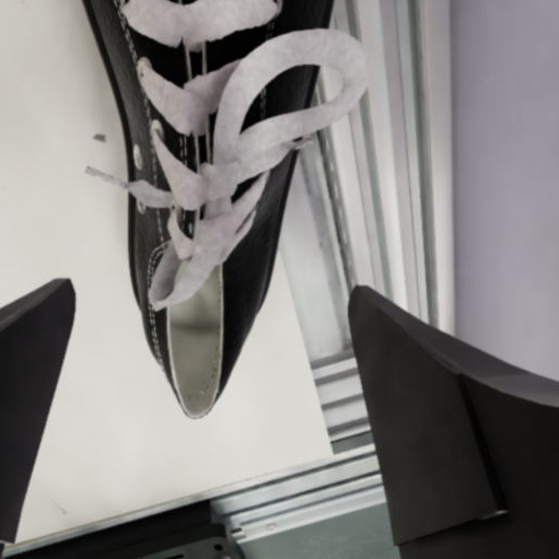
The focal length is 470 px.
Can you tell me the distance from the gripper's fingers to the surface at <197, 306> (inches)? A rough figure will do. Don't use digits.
Three inches.

